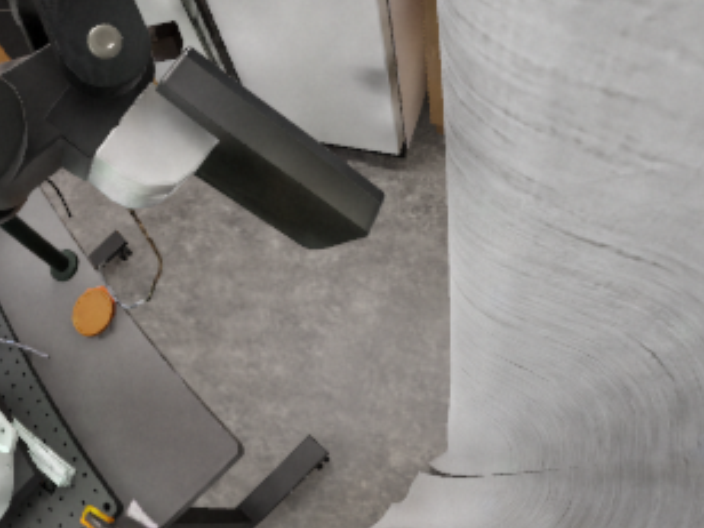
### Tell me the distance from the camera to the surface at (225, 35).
I'd say 133 centimeters.

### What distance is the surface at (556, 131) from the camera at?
It's about 7 centimeters away.

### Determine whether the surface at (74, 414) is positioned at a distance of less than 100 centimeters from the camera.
Yes.

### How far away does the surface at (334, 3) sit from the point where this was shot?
111 centimeters or so.

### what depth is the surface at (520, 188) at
9 centimeters from the camera.

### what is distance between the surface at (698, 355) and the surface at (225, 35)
roughly 145 centimeters

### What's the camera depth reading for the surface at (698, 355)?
Around 10 centimeters.

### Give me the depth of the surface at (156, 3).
That's 128 centimeters.

